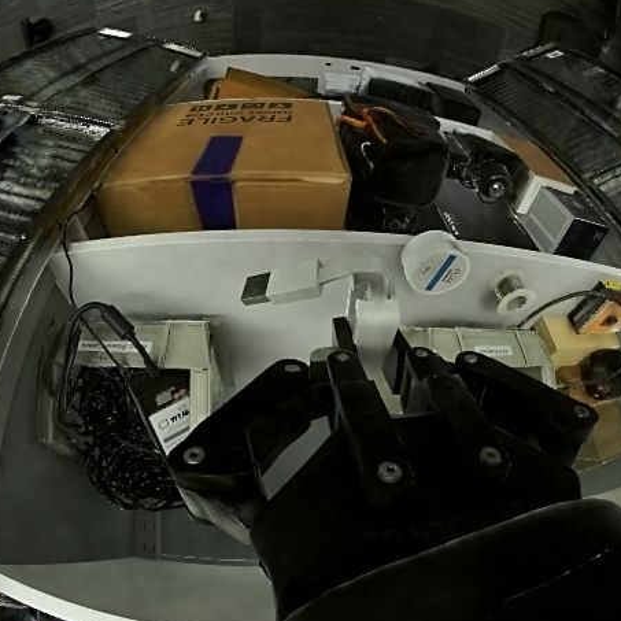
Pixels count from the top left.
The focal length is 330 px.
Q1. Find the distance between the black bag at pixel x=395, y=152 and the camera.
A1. Its depth is about 41.7 cm.

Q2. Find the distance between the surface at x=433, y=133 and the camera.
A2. Its depth is about 47.3 cm.

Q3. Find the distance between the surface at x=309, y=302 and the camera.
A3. Its depth is about 37.4 cm.

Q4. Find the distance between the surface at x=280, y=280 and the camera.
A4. Its depth is about 12.0 cm.

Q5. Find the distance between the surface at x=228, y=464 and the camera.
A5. Its depth is about 7.4 cm.

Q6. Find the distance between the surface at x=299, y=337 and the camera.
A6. Its depth is about 43.4 cm.

